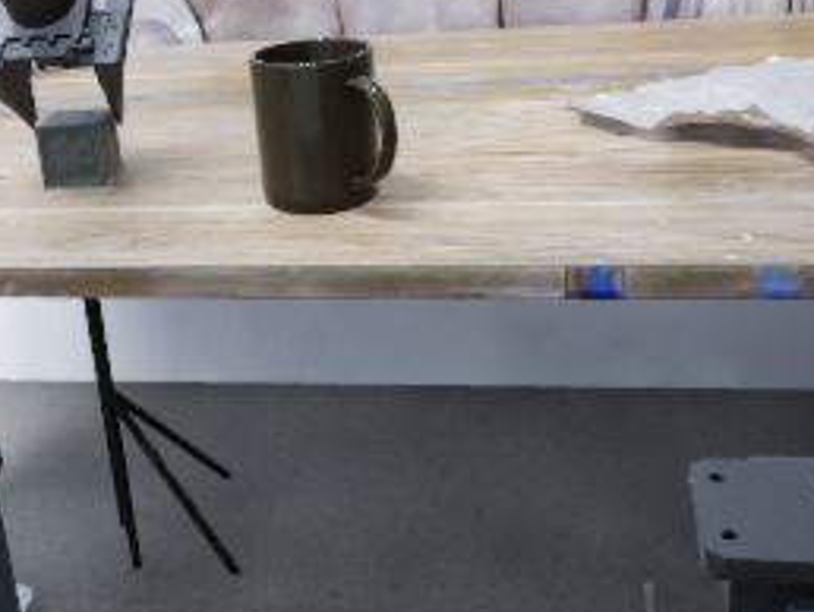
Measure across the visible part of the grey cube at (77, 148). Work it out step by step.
True size ≈ 6.7 cm
Opposite edges: (37, 151), (119, 145)
Apparent size = sqrt((119 - 37)^2 + (151 - 145)^2) = 82 px
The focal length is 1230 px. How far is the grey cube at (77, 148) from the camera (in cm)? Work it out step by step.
Depth = focal length * true size / apparent size = 1230 * 6.7 / 82 = 100.5 cm
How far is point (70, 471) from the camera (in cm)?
225.9
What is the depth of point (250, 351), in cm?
249.7
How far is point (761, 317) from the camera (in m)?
2.249
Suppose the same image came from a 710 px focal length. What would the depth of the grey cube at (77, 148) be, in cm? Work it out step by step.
Depth = focal length * true size / apparent size = 710 * 6.7 / 82 = 58.0 cm
